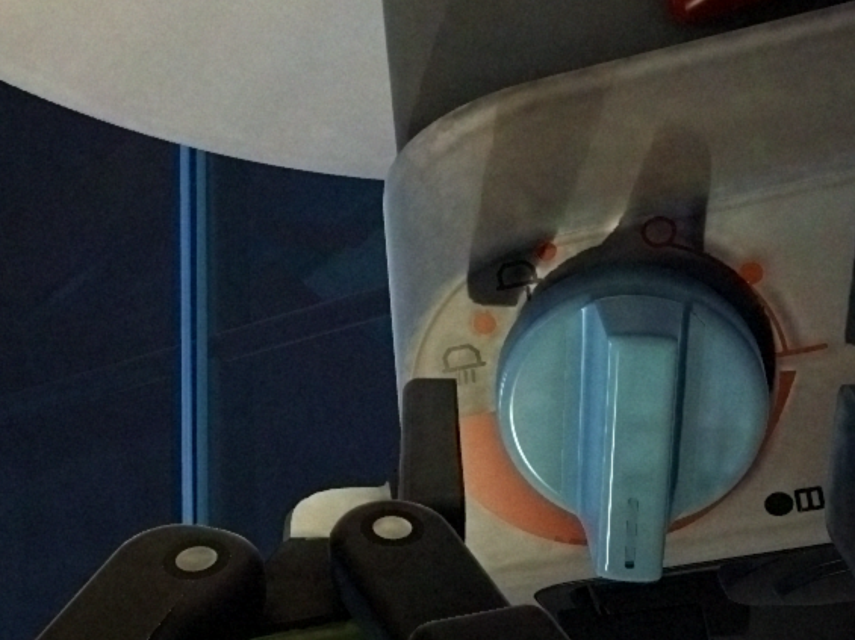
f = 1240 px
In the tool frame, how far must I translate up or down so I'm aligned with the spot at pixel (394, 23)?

Shift 4.4 centimetres up.

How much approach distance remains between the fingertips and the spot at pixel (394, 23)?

Around 9.5 centimetres forward.

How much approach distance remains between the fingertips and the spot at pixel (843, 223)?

Around 1.9 centimetres forward.

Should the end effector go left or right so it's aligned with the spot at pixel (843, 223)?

Should be right.

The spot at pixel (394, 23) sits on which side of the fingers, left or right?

Left.

